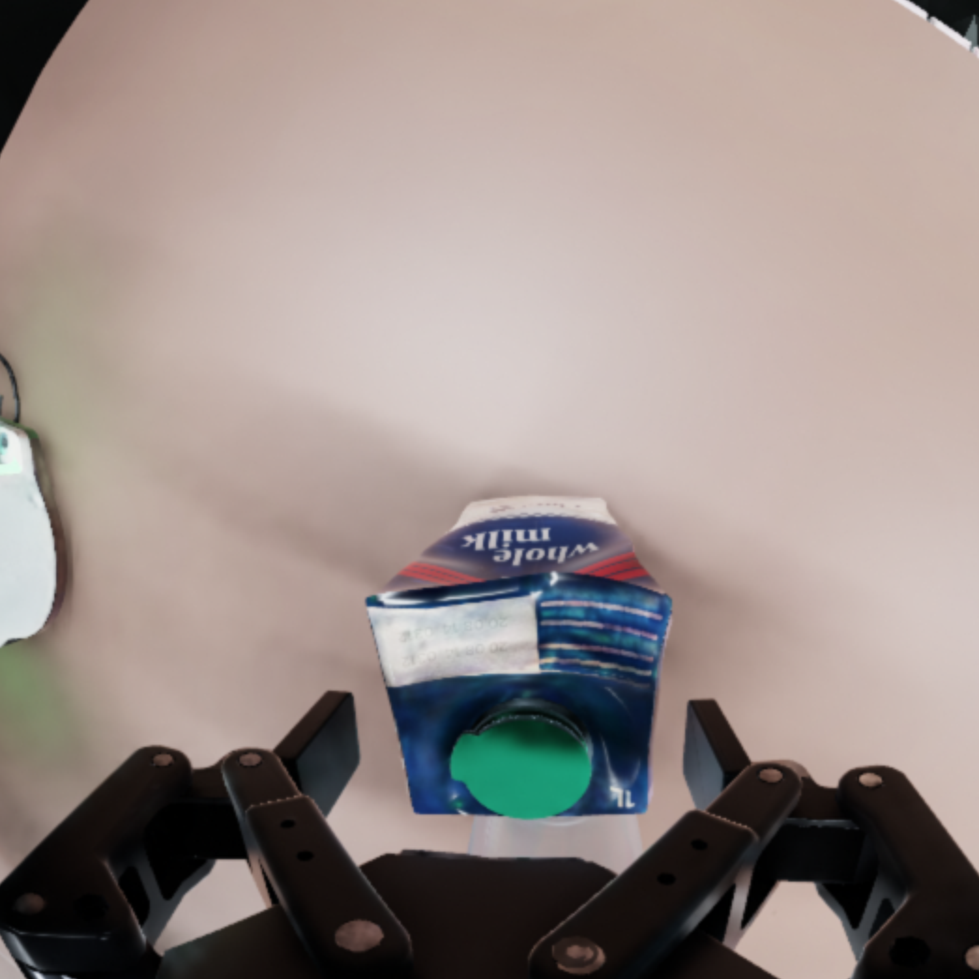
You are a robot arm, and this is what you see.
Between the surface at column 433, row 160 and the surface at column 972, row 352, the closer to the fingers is the surface at column 433, row 160.
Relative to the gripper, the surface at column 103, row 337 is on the left.
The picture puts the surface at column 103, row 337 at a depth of 0.320m.
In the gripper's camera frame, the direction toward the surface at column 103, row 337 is up.
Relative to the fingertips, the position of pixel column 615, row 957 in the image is lower.
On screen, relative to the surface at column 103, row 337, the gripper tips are lower.
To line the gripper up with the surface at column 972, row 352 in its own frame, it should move 0.274m right and 0.131m up.
